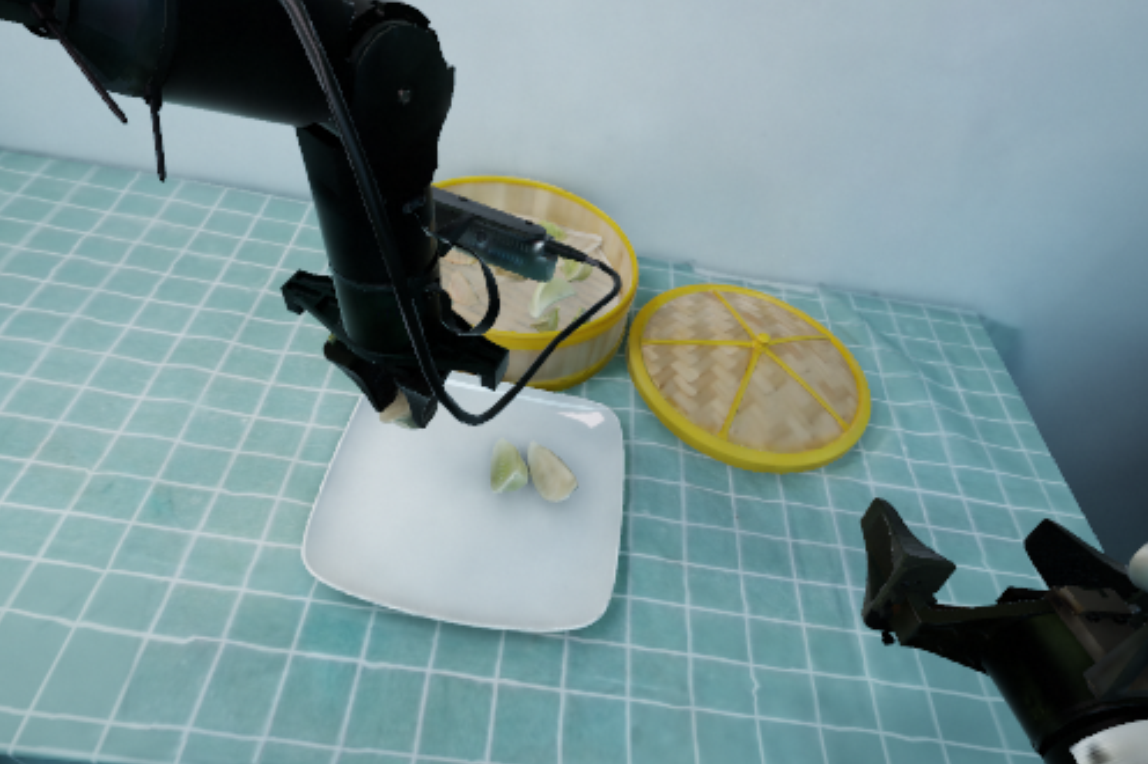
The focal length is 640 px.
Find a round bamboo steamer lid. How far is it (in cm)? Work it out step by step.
Location: (718, 385)
Edges: (632, 321), (860, 436)
Apparent span = sqrt((860 - 632)^2 + (436 - 321)^2) = 255 px
Actual span ≈ 25.3 cm
Depth = focal length * actual span / apparent span = 640 * 25.3 / 255 = 63.5 cm
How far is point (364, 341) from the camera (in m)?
0.36
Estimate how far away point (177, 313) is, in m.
0.61
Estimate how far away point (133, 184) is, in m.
0.71
